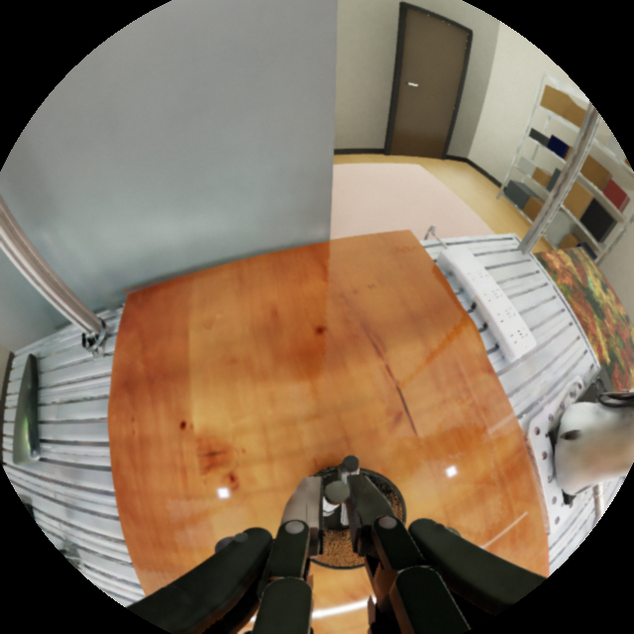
camera distance the white power strip seen at (x=494, y=323) minus the spot at (x=178, y=416): 4.3cm
sensor-to-spot at (x=242, y=415) distance: 27.2cm
the spot at (x=381, y=229) observed depth: 55.2cm
the spot at (x=355, y=231) camera depth: 54.5cm
lens-to-spot at (x=233, y=171) distance: 27.3cm
the spot at (x=114, y=277) depth value: 33.3cm
viewer distance to the spot at (x=400, y=436): 25.7cm
